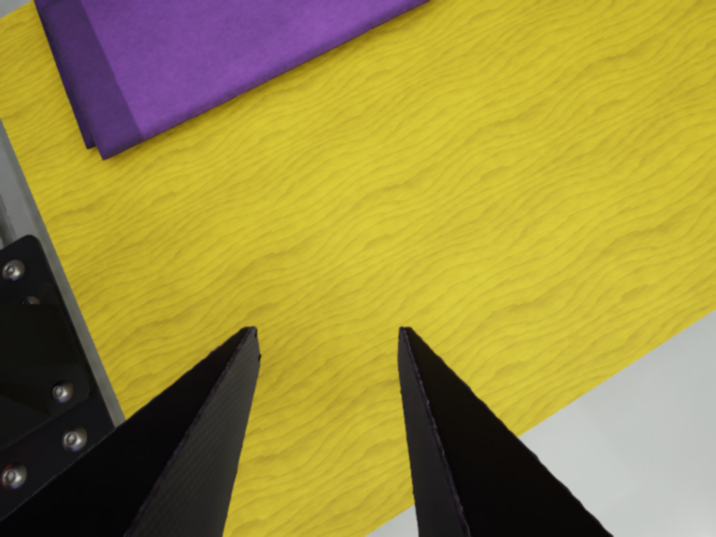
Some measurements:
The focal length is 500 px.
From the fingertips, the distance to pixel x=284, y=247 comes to 0.12 meters.
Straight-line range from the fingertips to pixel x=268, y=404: 0.11 meters.
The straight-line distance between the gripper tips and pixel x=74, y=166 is 0.22 meters.
